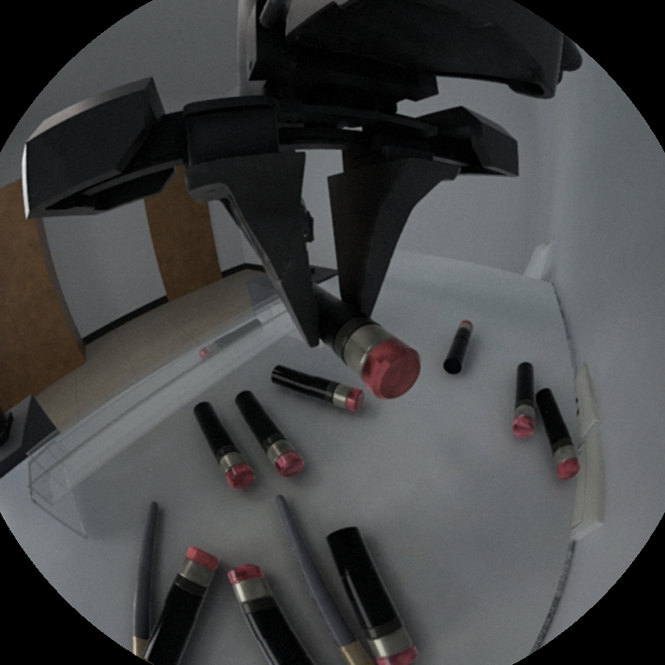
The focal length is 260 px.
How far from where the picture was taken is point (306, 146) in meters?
0.075

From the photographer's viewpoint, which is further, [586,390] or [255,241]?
[586,390]

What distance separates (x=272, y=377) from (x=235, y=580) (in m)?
0.164

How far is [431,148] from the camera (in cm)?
9.0

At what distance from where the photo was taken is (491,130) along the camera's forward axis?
6.9 cm

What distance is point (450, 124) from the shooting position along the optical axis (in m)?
0.078

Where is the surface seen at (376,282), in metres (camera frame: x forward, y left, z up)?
(0.100, -0.017, 0.020)

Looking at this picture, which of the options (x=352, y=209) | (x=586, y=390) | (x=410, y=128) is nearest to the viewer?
(x=410, y=128)

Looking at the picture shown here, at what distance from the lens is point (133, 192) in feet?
0.239

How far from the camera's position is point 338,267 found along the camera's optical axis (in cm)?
11.5

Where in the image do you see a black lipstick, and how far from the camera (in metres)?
(344, 545), 0.096 metres

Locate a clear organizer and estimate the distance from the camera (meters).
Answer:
(273, 323), 0.208 meters

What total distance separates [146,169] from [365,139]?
76 millimetres

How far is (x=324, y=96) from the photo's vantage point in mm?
64

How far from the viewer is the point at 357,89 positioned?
0.062 metres

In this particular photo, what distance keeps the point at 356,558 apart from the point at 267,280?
48.2 centimetres

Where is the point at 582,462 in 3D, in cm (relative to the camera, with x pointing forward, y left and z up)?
(10.9, -18.2, -9.5)

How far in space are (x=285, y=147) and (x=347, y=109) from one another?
0.025 m

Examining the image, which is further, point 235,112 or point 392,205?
point 392,205
